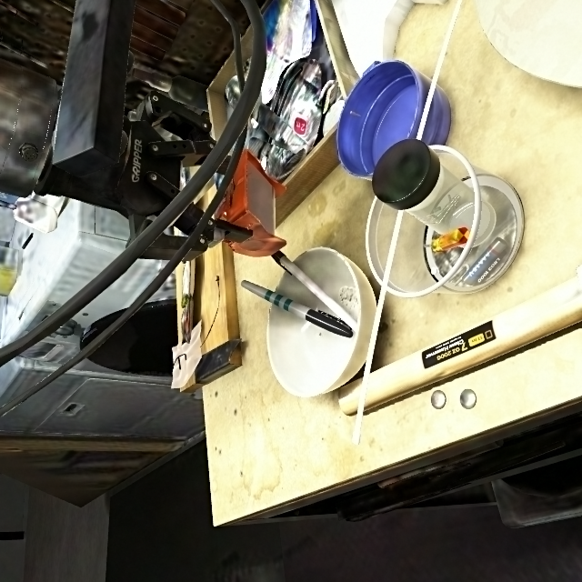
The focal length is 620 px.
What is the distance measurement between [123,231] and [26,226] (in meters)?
0.544

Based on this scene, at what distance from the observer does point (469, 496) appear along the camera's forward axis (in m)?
1.001

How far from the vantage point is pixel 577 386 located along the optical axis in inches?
16.48

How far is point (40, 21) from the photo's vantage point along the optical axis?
802 mm

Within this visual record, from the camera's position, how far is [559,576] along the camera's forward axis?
135.2 centimetres

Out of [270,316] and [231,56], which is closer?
[270,316]

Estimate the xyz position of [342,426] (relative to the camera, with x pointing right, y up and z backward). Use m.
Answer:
(0.050, -0.132, -0.605)

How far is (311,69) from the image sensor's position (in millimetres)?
688

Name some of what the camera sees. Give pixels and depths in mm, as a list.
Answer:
- hammer (433, 360): 495 mm
- white stick (376, 325): 495 mm

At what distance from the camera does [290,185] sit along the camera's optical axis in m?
0.687

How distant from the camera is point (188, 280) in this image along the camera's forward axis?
0.850 meters

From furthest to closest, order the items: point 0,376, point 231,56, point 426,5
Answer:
point 0,376 > point 231,56 > point 426,5

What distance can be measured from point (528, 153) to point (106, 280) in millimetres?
341

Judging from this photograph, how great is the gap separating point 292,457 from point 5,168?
0.408m

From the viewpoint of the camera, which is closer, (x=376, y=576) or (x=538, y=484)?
(x=538, y=484)

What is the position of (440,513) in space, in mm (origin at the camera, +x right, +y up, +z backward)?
(396, -589, -1645)

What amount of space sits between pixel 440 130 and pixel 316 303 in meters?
0.213

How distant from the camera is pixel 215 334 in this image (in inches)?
31.57
